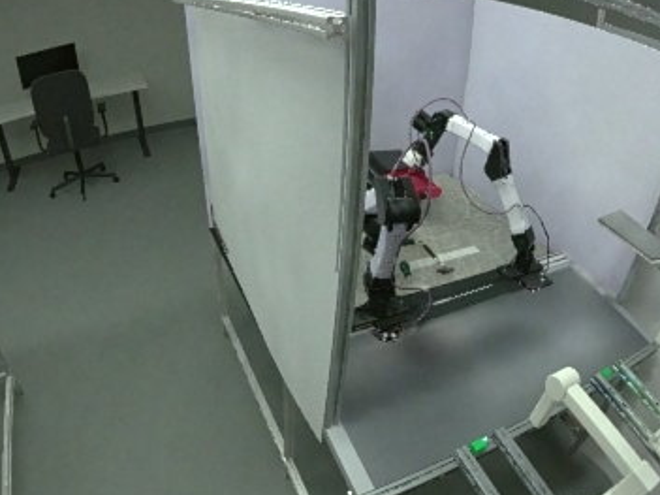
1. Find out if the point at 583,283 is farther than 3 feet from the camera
yep
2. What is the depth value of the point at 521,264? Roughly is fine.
It's about 5 feet away.
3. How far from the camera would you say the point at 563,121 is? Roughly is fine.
5 feet or so.
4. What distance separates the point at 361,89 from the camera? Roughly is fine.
It's about 2 feet away.
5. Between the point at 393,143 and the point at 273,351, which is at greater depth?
The point at 393,143 is further.
